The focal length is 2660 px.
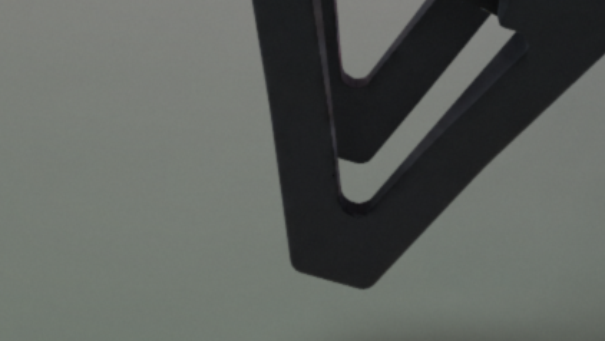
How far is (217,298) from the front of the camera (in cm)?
60.6

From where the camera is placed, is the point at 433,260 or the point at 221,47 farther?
the point at 221,47

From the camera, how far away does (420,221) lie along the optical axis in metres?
0.45

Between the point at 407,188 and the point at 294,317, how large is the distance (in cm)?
15.4

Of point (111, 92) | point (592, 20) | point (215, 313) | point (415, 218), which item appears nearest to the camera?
point (592, 20)

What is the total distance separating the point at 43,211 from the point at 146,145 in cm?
4.8

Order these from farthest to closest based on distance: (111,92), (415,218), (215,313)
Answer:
(111,92)
(215,313)
(415,218)

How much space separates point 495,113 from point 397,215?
2.8 centimetres

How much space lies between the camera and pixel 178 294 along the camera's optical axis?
0.61 metres

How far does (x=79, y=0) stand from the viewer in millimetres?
791

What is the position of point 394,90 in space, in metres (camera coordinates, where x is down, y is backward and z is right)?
(-0.015, -0.506, 0.018)

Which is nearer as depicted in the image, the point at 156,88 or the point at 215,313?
the point at 215,313

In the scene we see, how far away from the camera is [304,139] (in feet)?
1.46

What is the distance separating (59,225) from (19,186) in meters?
0.03

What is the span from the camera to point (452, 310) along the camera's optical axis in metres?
0.60

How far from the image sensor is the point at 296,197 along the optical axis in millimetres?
452

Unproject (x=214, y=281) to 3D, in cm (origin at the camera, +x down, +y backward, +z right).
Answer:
(2.6, -61.5, -2.0)

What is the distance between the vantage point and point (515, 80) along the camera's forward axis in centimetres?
43.0

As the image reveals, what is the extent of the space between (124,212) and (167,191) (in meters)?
0.02

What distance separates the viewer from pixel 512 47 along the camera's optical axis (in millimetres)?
436

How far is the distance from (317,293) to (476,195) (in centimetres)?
6.8

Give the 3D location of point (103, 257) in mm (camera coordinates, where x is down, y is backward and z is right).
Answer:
(20, -627, -47)

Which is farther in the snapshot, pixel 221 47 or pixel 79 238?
pixel 221 47
